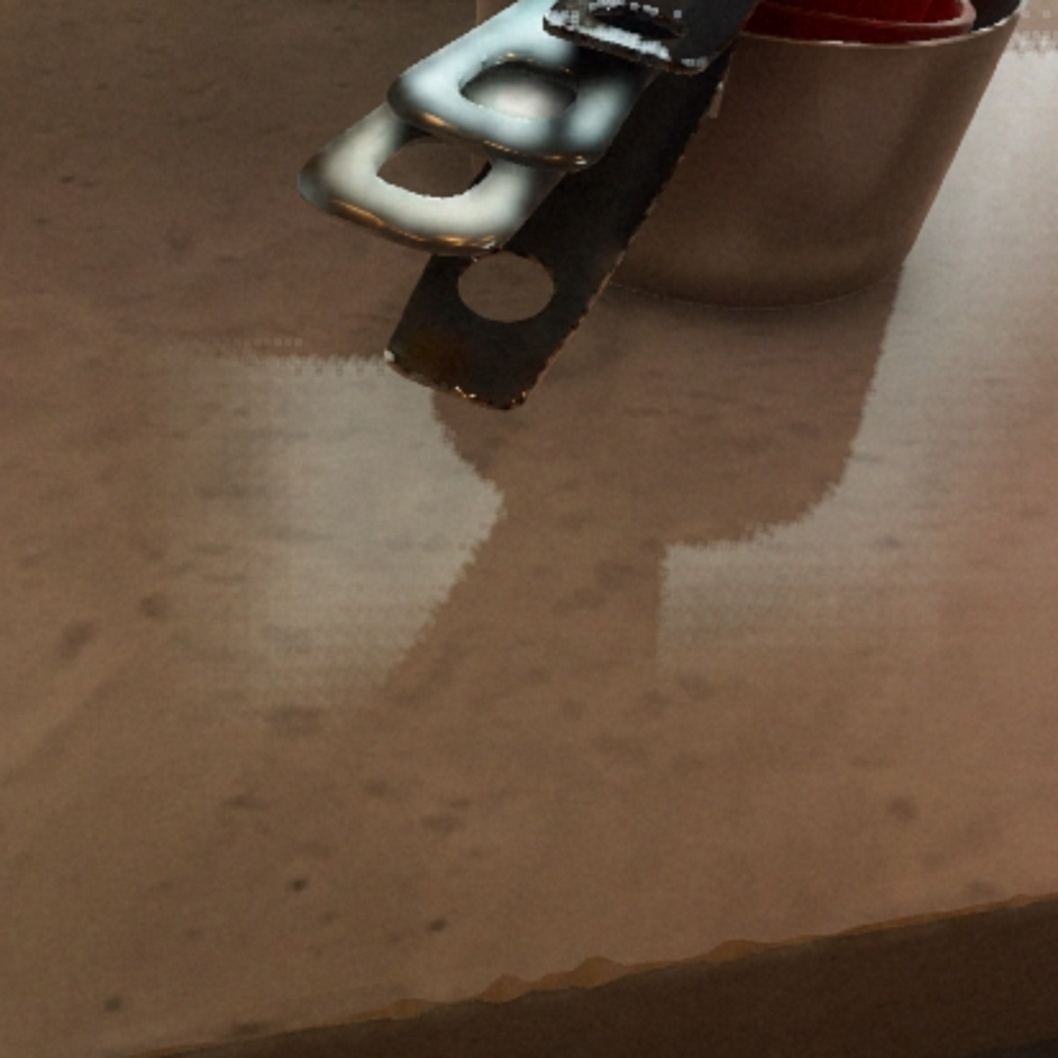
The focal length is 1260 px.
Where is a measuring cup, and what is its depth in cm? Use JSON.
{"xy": [339, 178], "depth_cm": 10.7}
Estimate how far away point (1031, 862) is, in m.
0.123
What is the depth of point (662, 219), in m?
0.179
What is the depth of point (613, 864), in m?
0.116
